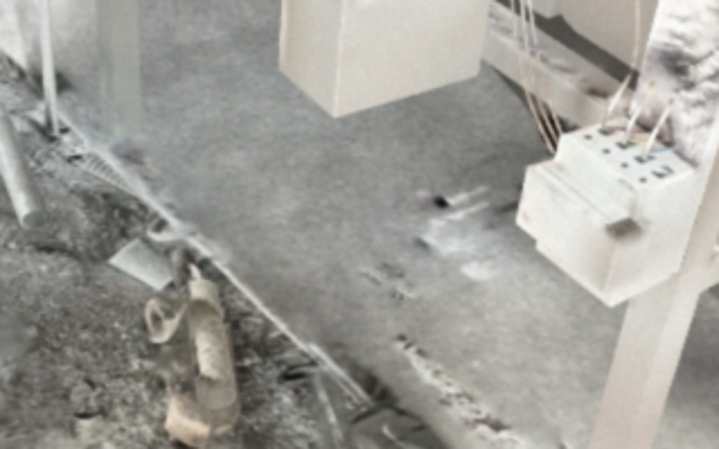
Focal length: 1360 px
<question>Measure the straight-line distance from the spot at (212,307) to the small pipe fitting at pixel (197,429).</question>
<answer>0.14 metres</answer>
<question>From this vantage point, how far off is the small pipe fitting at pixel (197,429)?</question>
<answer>1.33 metres</answer>
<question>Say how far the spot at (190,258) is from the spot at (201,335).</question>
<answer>0.11 metres</answer>
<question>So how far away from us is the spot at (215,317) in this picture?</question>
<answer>1.40 metres</answer>
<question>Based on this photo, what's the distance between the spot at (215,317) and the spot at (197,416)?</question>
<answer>0.12 metres</answer>
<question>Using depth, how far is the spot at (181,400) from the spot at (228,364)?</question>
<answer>0.07 metres</answer>
